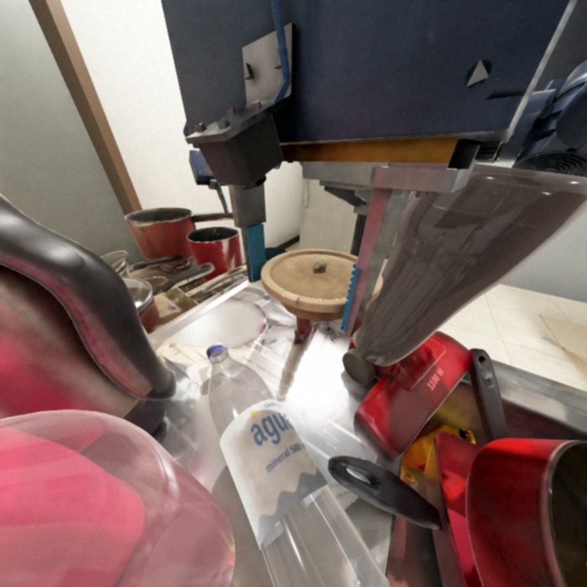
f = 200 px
For this photo, is the saucepan at (148,312) or pixel (505,455) closer to the camera? pixel (505,455)
What distance is the black handled pan at (397,498) from the camera at in meters? No need to be exact. Just the number. 0.18
Nearer to camera: pixel (302,261), or pixel (338,325)? pixel (302,261)
Give the depth of pixel (305,493) relative to the camera. (in meters) No need to be exact. Just the number. 0.15
Please identify which of pixel (149,296) and pixel (261,437) is nearest the camera. pixel (261,437)
Report the depth value at pixel (510,547). (in meters) No need to be exact. Just the number. 0.15
Can you estimate how far the black handled pan at (397,498) is from the saucepan at (148,312) in meters? No need to be exact. Just the number. 0.49
